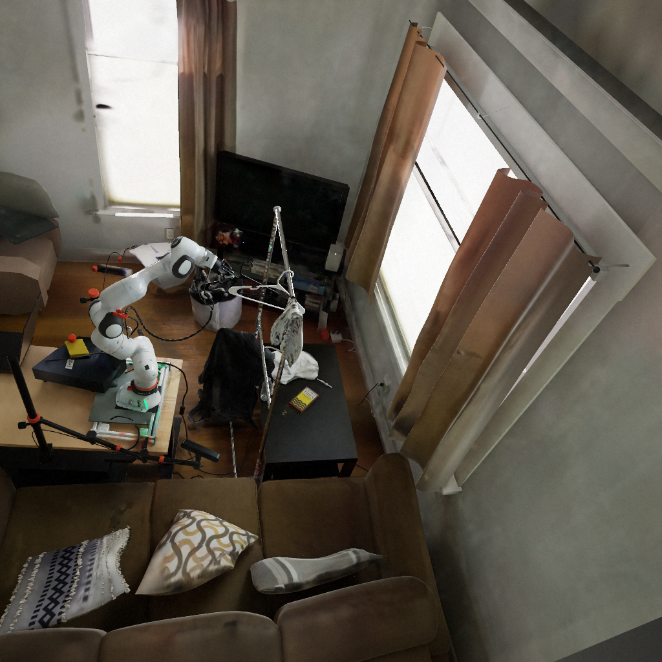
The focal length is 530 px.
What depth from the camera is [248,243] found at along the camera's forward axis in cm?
418.6

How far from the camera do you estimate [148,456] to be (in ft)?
7.603

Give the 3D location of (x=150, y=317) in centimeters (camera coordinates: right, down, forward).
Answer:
(-143.1, -10.5, 419.6)

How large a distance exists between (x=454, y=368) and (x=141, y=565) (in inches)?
70.21

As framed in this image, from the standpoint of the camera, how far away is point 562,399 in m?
2.090

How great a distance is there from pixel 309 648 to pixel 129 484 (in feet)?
4.252

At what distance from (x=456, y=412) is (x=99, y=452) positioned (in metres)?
2.091

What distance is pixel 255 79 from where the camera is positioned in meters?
3.608

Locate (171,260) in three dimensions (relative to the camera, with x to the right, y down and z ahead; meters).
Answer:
(-0.714, -0.314, 2.374)

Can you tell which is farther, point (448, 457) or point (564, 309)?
point (448, 457)

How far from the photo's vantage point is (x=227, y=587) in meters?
2.580

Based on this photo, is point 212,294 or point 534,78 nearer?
point 534,78

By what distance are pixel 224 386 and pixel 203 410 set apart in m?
0.228

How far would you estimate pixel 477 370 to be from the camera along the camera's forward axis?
2352mm

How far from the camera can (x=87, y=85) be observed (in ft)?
11.255

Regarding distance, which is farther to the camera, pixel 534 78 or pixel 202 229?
pixel 202 229

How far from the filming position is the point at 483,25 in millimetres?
2618
